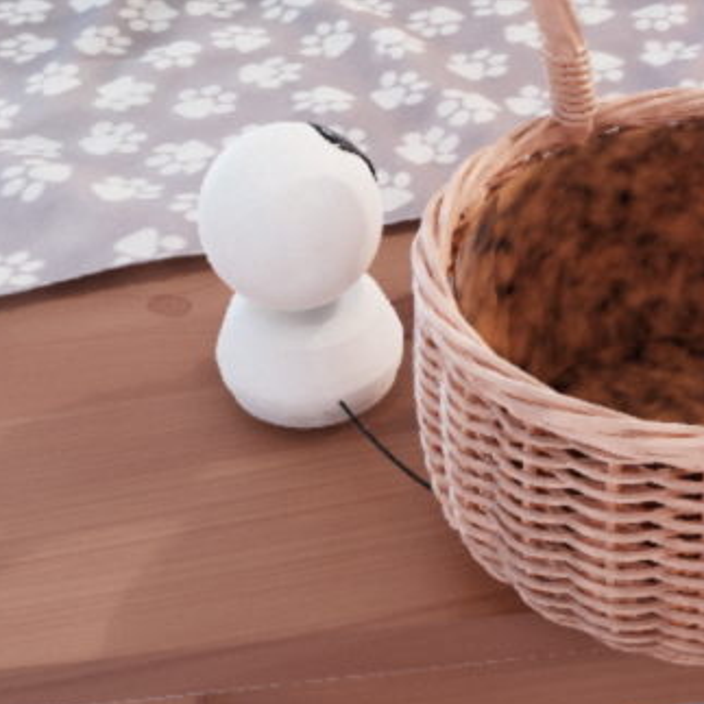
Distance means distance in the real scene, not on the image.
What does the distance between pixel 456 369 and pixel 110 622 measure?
0.160m

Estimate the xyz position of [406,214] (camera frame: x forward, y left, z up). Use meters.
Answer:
(0.791, -0.024, 0.061)

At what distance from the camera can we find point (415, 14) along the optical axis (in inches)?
37.16

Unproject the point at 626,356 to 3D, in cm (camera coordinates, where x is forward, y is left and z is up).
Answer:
(68.0, -10.5, -0.2)

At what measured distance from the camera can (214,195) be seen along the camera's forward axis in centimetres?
64.6

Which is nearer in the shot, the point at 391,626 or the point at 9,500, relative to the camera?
the point at 391,626

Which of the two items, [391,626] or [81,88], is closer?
[391,626]

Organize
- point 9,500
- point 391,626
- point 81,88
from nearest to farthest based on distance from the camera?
1. point 391,626
2. point 9,500
3. point 81,88

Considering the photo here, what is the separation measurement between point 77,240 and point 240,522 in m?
0.193

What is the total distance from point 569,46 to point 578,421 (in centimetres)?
16.9

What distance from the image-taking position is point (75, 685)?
617 millimetres

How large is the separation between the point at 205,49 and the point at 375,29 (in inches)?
3.49

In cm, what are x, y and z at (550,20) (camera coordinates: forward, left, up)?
(61.4, -6.9, 11.6)

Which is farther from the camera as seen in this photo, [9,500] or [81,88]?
[81,88]

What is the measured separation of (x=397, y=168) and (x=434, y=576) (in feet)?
0.830

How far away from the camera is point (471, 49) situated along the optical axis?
909 mm

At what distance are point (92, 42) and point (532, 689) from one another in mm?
436

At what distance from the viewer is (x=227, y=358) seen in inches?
27.10

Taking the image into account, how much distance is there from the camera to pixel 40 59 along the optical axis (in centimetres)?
92.9

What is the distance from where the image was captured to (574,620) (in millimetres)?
566

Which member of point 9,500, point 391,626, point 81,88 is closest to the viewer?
point 391,626

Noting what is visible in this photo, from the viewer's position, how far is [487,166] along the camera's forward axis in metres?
0.615

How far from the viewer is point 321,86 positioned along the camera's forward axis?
34.96 inches
